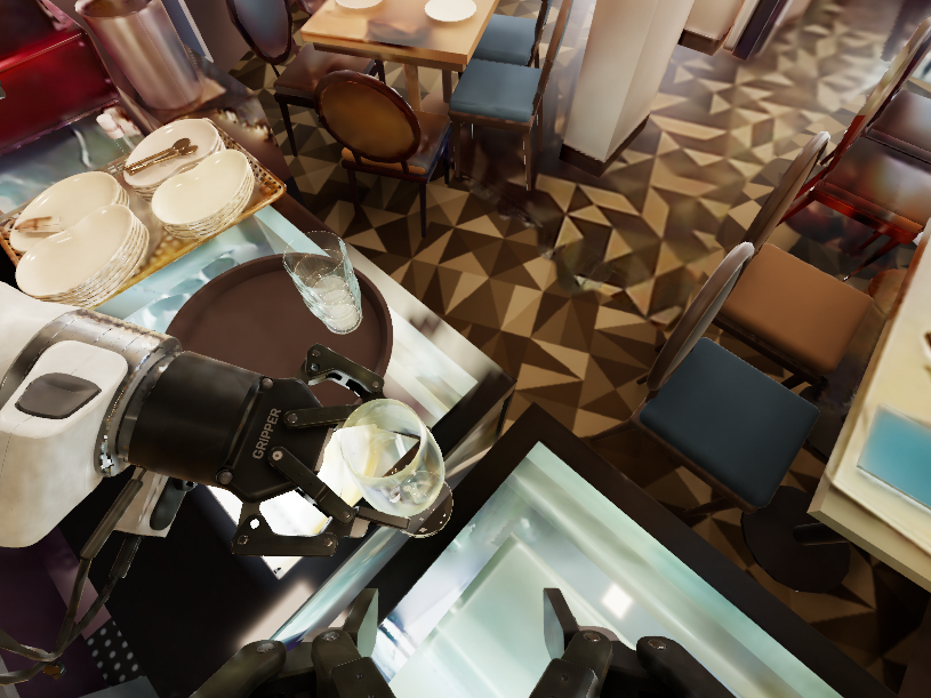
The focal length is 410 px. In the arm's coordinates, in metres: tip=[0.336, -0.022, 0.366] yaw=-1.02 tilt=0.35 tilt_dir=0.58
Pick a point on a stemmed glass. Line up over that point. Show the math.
Stemmed glass: at (407, 447)
Going straight down, the gripper lands at: (464, 584)
Error right in the image ≈ -0.044 m
Error up in the image ≈ 0.103 m
Image right, in the arm's axes = (cos(yaw), sin(yaw)) = (cos(-1.02), sin(-1.02)) = (0.523, -0.852)
Image up, in the arm's axes = (-sin(yaw), cos(yaw)) = (0.852, 0.523)
Move = error right × image right + error up × image up = -0.044 × (0.523, -0.852) + 0.103 × (0.852, 0.523) = (0.065, 0.091) m
Goal = tip + move = (0.336, -0.022) + (0.065, 0.091) = (0.401, 0.069) m
Length of the move = √(0.065² + 0.091²) = 0.112 m
Lined up before moving (within 0.02 m)? 0.112 ≥ 0.02, so no
